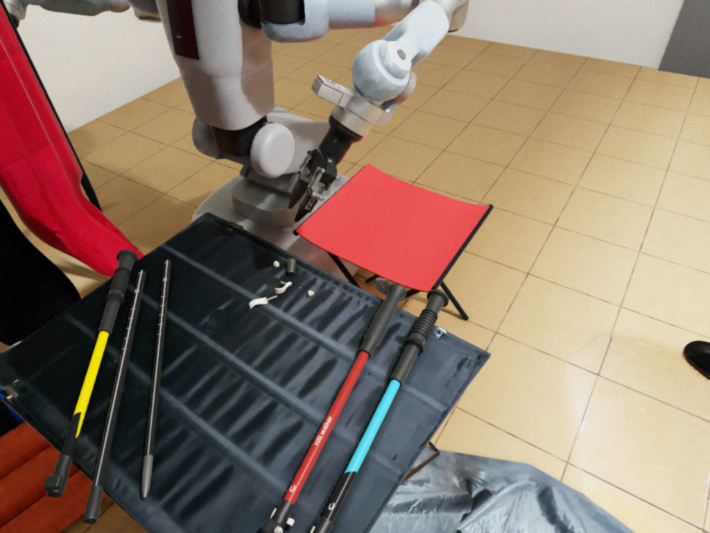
Input: The spot at pixel <450, 331> closer than 2.9m to the lens?
Output: Yes.
Input: Depth reading at the spot at pixel <679, 258>? Answer in m.
Output: 1.76m.
Input: the depth at the blue trekking pole at <342, 489>? Answer in m.
Output: 0.71m.
Input: From the spot at pixel <525, 341>, how far is the red trekking pole at <273, 523>? Answer in m.
Output: 1.07m.
Input: Out of the red trekking pole at <273, 523> and the red folding stool at <391, 229>, which one is the farther away?
Output: The red folding stool.
Input: Please tell me whether the spot at pixel <335, 295> or the spot at pixel <378, 57> is farther from the camera.
Output: The spot at pixel <335, 295>.
Input: I'm trying to tell which is farther from the camera, the spot at pixel <674, 497> or the spot at pixel <525, 341>.
Output: The spot at pixel <525, 341>.
